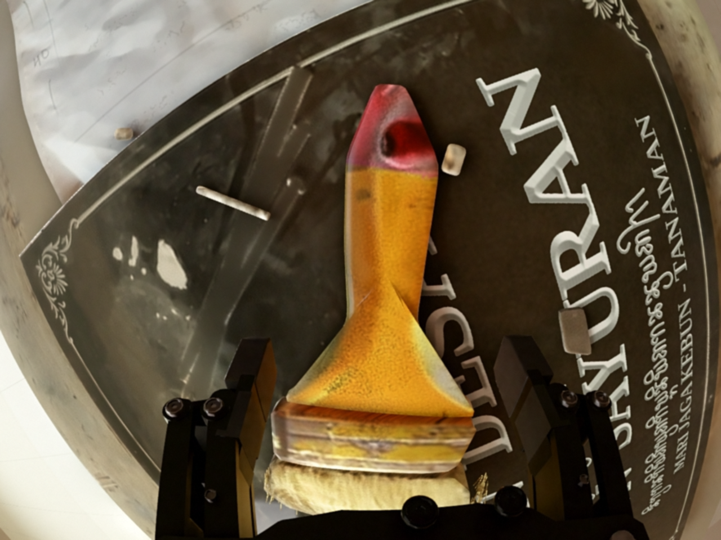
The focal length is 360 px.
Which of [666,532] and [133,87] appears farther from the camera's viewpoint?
[666,532]

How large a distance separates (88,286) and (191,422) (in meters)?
0.150

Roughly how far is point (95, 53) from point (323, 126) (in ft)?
0.530

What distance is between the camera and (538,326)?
0.519ft

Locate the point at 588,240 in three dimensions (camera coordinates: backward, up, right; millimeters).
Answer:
(-148, 14, 110)

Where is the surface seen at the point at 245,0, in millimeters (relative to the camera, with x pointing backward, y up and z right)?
(-141, 138, -59)

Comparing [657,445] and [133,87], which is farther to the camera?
[657,445]

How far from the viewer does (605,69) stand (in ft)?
0.419

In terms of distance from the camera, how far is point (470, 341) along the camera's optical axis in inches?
6.32

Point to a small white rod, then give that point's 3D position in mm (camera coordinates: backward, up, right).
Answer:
(203, 192), at (-145, 35, -70)

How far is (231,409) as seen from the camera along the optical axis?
0.074 m

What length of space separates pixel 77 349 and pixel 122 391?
0.041m

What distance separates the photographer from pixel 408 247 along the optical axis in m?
0.143

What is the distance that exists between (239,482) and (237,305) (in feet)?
0.351

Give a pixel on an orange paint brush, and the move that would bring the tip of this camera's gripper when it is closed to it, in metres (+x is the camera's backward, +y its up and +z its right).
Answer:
(366, 412), offset (-0.055, -0.041, -0.006)

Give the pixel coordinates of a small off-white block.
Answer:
[448,163]

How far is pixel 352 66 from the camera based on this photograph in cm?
13.5

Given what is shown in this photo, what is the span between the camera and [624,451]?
0.178 meters

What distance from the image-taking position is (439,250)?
15.2cm

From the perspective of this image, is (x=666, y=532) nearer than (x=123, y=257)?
No
